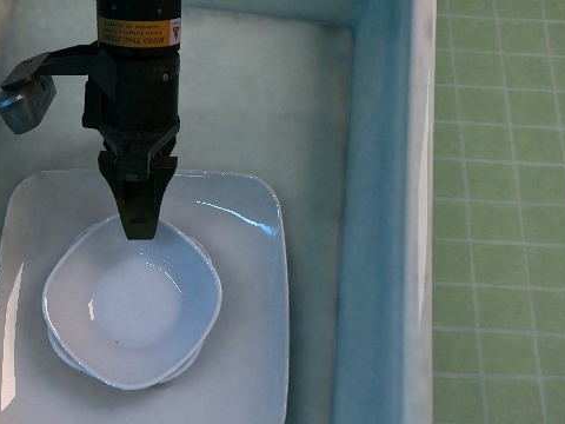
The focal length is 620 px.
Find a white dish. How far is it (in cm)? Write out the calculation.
Position in the image: (104, 291)
Edges: (73, 360), (191, 241)
Apparent span = √((191 - 73)² + (360 - 241)²) = 168 px
Real span ≈ 12.8 cm
Distance = focal length × real span / apparent span = 620 × 12.8 / 168 = 47.2 cm
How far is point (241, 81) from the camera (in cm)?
59.3
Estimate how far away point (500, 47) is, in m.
0.621
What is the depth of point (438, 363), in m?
0.519
